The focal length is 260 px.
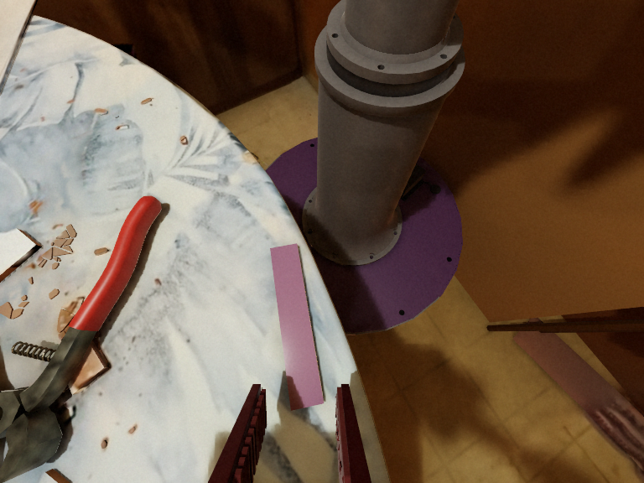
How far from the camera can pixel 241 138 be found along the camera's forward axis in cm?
114.9

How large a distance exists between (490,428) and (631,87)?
862 millimetres

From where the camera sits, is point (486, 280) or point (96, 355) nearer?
point (96, 355)

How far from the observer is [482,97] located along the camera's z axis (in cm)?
52.9

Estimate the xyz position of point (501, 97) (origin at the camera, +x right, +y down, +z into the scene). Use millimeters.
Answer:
(341, -274, 497)

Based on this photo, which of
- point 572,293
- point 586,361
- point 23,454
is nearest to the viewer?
point 23,454

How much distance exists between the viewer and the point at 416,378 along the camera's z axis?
811 mm

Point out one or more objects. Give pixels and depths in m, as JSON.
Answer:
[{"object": "red handled tile nippers", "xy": [18, 417], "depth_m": 0.142}, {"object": "striped floor rug", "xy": [582, 389], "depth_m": 0.777}, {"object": "purple rectangular block", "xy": [295, 327], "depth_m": 0.168}]

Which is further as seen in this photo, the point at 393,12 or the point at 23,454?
the point at 393,12

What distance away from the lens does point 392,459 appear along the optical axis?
73.9 cm

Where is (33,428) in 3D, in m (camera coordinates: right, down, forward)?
(-0.155, 0.100, 0.140)

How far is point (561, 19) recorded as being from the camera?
1.221 ft

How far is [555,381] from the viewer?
79.0 centimetres

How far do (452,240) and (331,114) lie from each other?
0.486 metres

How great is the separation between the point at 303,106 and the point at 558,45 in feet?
3.239

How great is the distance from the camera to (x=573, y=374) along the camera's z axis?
0.791 m

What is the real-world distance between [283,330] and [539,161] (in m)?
0.577

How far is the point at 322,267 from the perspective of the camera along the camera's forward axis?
625mm
